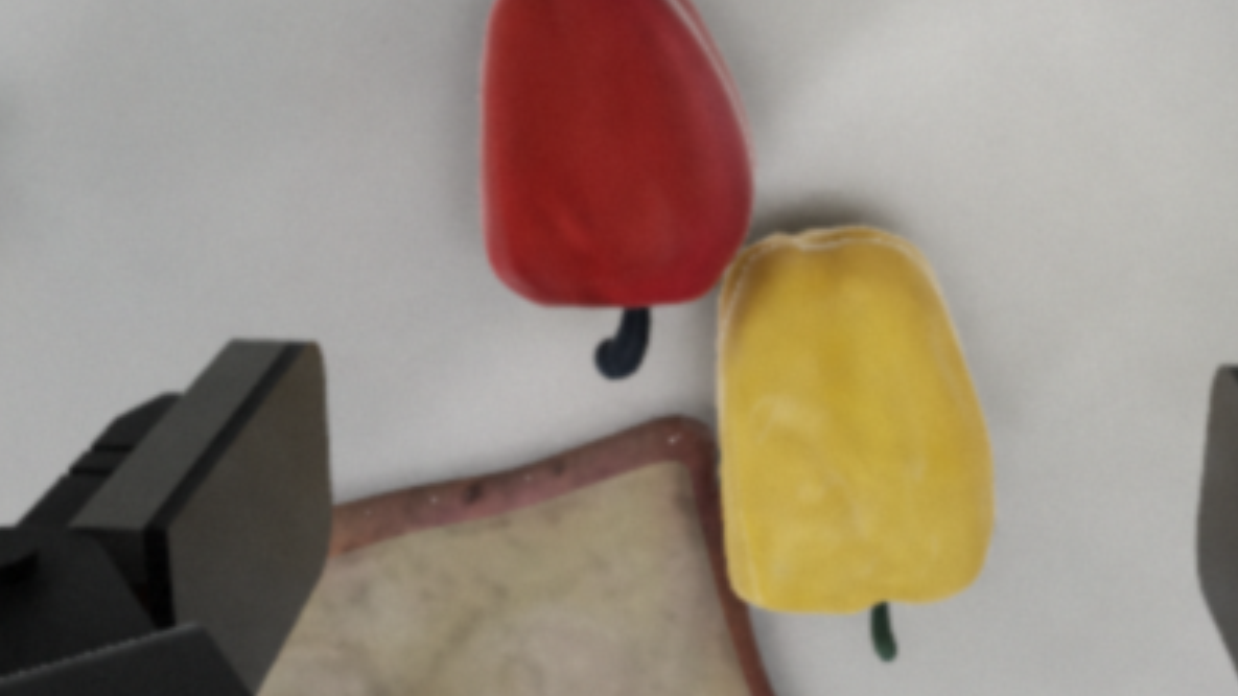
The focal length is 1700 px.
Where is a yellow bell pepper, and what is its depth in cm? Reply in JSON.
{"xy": [879, 358], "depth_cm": 37.8}
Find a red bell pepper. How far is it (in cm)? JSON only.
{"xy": [659, 167], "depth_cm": 35.9}
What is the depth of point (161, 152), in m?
0.417
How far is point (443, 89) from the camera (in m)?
0.414
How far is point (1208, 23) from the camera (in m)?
0.413
